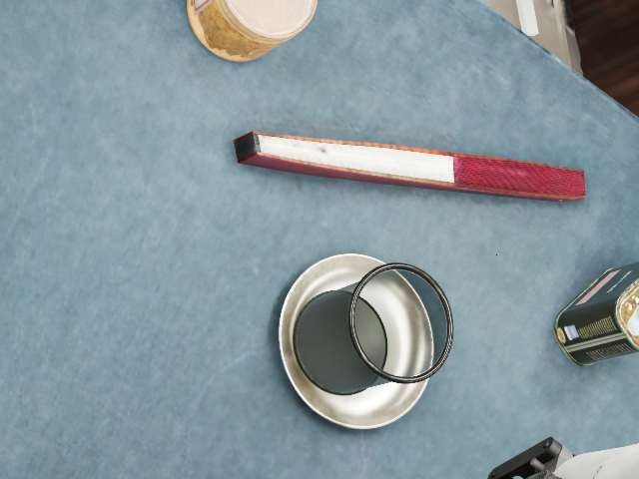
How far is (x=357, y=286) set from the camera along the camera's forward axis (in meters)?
1.40

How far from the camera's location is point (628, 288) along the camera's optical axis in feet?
5.02

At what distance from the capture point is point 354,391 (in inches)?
58.47

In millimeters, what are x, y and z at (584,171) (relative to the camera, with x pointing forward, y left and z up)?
(1635, -231, 60)

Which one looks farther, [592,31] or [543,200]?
[592,31]

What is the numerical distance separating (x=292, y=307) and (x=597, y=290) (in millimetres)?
281

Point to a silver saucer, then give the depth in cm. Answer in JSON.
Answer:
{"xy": [387, 406], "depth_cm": 149.8}

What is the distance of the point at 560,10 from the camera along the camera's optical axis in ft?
7.66

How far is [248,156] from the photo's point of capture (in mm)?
1472

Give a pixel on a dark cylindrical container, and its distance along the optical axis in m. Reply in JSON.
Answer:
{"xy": [393, 325], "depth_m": 1.495}

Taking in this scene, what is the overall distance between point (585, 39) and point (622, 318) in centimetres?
85.5

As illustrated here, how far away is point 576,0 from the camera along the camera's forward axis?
2328mm

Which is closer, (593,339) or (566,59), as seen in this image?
(593,339)

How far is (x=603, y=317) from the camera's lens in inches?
60.48

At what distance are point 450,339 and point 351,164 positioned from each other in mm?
176

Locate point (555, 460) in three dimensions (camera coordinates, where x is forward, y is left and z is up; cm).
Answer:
(112.0, -14.1, -13.2)

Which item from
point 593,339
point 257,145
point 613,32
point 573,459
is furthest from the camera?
point 613,32

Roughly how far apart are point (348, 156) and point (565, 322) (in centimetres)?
24.2

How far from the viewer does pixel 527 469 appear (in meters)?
1.14
